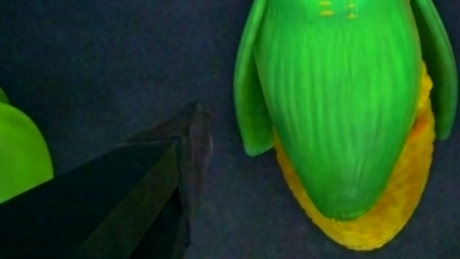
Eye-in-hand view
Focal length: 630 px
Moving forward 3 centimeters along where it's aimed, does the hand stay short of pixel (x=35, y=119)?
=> no
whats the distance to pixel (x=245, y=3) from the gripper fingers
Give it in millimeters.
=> about 36 millimeters
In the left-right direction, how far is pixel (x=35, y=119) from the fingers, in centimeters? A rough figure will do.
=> 8 centimeters to the left
